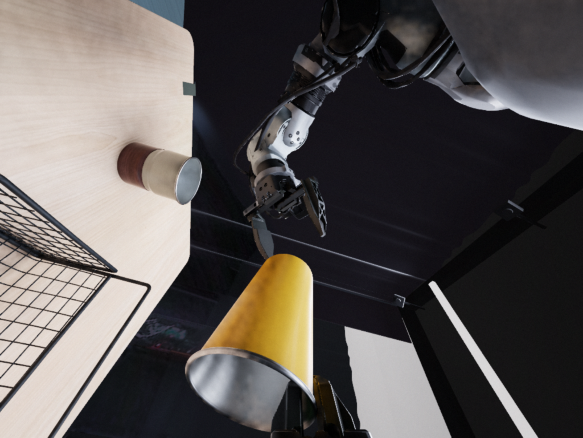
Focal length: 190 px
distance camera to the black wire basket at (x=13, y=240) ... 6.8 inches
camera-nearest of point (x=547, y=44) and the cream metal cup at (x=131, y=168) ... Point (x=547, y=44)
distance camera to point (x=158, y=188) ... 10.5 inches
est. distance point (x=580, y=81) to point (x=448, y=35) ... 4.9 inches
